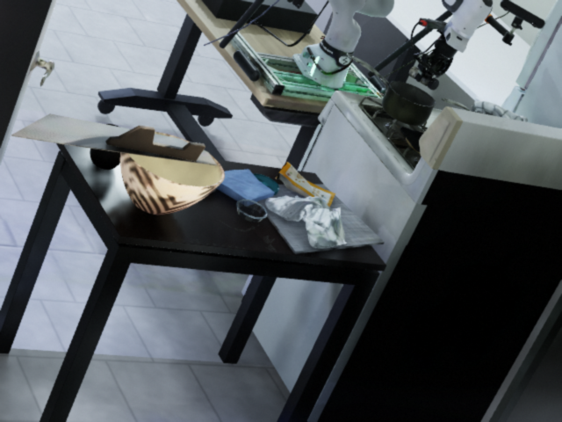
Operator: Does the orange packet at (x=294, y=185) fall at a range of less than 30 ft from the camera?
A. No
B. Yes
Robot: B. Yes
Operator: How far is the small clear container at (x=247, y=213) from where the picture was taken?
A. 14 ft
B. 67 ft
C. 31 ft
D. 6 ft
Robot: A. 14 ft
Operator: Does the point at (x=519, y=124) lie beyond 34 ft of the camera?
A. Yes
B. No
Robot: B. No
Operator: Along the viewing direction, how far away is the blue cloth at (x=234, y=179)?
A. 4 ft
B. 8 ft
C. 14 ft
Robot: C. 14 ft
Operator: How far is the checked towel at (x=318, y=227) from where the picture was taken?
A. 14 ft
B. 26 ft
C. 8 ft
Robot: A. 14 ft
Operator: How far back from the lens is the point at (x=294, y=75)?
A. 45 ft
B. 28 ft
C. 73 ft
D. 17 ft
Robot: D. 17 ft
Operator: Which is farther from the spot the photo was taken from, the point at (x=162, y=108) or the point at (x=340, y=105)?
A. the point at (x=340, y=105)
B. the point at (x=162, y=108)
Robot: B. the point at (x=162, y=108)
Operator: Find the distance between the pot at (x=407, y=98) and the camera.
A. 16 ft
B. 30 ft
Robot: A. 16 ft
